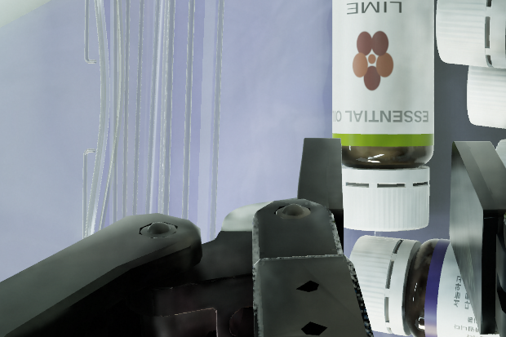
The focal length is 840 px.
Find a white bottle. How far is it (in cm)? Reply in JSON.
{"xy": [400, 99], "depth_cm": 18.6}
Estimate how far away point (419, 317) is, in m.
0.18
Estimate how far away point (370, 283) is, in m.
0.19
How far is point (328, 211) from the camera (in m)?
0.12
